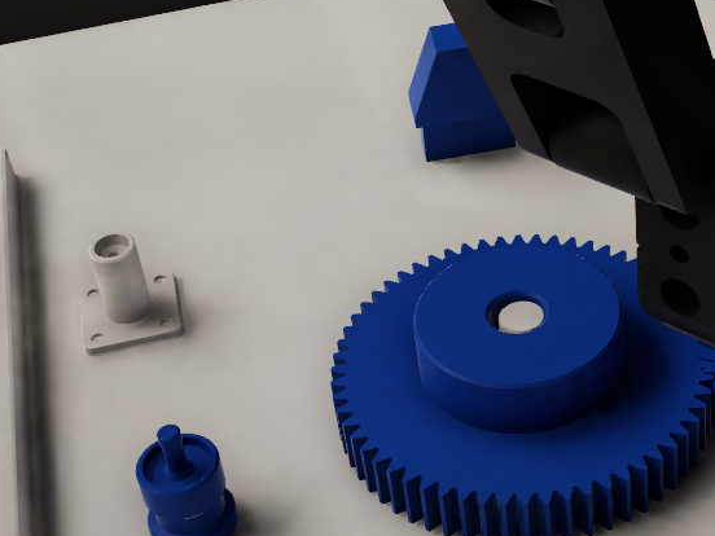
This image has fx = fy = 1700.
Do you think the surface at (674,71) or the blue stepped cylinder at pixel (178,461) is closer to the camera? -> The surface at (674,71)
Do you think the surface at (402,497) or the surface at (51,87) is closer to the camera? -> The surface at (402,497)
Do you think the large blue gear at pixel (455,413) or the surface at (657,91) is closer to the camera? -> The surface at (657,91)
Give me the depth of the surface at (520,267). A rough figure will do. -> About 28 cm
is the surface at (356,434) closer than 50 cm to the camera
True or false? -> True
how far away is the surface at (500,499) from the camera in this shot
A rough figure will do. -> About 26 cm
